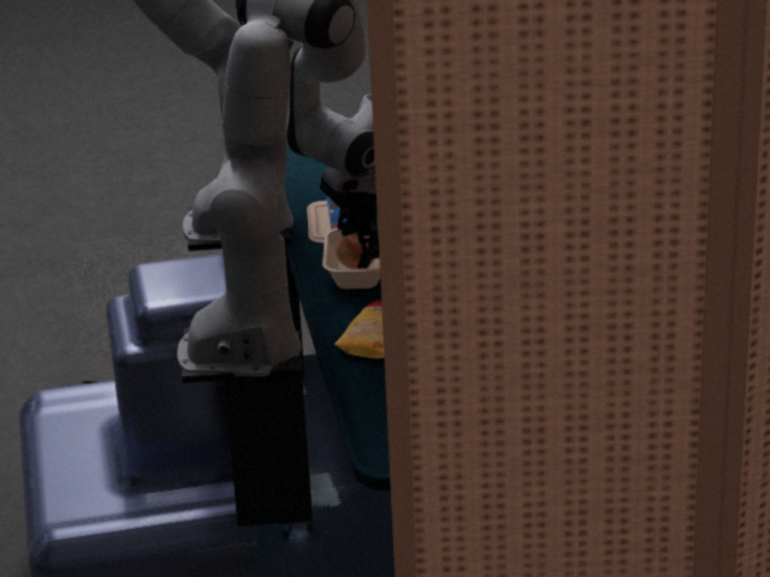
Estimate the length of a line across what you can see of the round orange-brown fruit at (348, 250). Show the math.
Actual size ≈ 6.4 cm
Edge pixels: (348, 234), (348, 268)
Size in the image = 268 − 234 = 34 px
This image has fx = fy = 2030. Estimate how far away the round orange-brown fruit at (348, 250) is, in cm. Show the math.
Depth = focal length × actual size ÷ size in the image = 2030 × 6.4 ÷ 34 = 382.1 cm
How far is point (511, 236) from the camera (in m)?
2.819
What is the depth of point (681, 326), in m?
2.897
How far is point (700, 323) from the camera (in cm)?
289.6
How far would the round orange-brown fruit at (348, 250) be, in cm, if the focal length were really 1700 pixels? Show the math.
Depth = focal length × actual size ÷ size in the image = 1700 × 6.4 ÷ 34 = 320.0 cm
